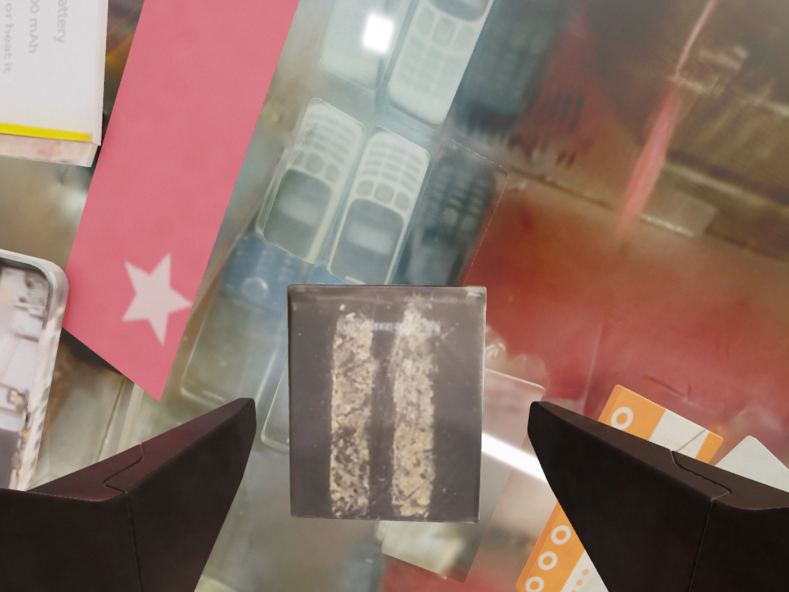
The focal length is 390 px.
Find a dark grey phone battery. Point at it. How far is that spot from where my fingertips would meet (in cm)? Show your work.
Where the fingertips would meet: pixel (391, 418), depth ≈ 11.0 cm
Dark grey phone battery: pixel (380, 388), depth ≈ 12.0 cm
Ahead = object depth − fingertip depth = 12.0 − 11.0 = 1.0 cm
Right of the fingertips ≈ -0.3 cm
Down from the fingertips ≈ -0.6 cm
Distance = √(ahead² + right² + down²) = √(1.0² + (-0.3)² + (-0.6)²) = 1.2 cm
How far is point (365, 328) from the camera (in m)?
0.118
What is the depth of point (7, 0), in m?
0.114
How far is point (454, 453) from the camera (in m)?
0.121
